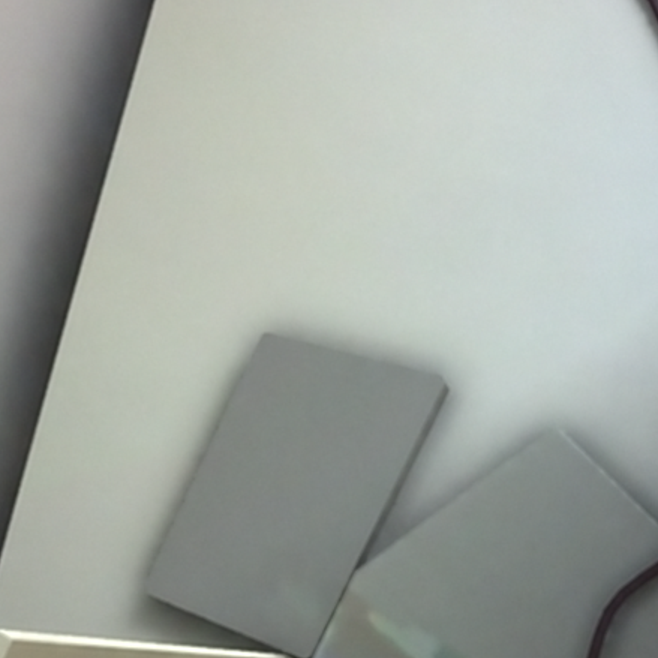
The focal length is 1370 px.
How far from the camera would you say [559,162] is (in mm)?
572

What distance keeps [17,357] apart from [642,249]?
312 millimetres

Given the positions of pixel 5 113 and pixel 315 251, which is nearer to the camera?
pixel 315 251

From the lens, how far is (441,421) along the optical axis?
556 millimetres

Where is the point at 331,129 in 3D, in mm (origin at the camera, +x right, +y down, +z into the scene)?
(1, -85, 599)

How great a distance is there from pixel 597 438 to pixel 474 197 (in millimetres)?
113

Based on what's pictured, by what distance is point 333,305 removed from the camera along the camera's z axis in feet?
1.898

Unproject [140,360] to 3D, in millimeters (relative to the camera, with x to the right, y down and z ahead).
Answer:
(-82, 14, 592)

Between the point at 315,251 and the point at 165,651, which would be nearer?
the point at 165,651

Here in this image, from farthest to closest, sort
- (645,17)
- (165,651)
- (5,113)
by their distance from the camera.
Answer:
(5,113) > (645,17) > (165,651)

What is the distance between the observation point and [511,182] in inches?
22.61

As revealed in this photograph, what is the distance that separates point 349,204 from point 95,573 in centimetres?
19.0

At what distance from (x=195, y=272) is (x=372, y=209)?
81mm

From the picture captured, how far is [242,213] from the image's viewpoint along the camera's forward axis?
59.9 cm

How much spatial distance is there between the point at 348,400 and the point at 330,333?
1.49 inches

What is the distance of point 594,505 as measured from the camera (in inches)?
20.42

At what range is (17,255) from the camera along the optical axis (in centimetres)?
66.7

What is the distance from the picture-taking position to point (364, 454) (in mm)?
543

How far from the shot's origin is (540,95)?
1.906 ft

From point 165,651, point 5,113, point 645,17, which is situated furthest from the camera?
point 5,113

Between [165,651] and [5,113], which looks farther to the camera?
[5,113]

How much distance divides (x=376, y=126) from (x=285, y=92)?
0.045m

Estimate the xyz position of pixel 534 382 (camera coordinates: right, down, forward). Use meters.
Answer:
(0.081, 0.022, 0.551)
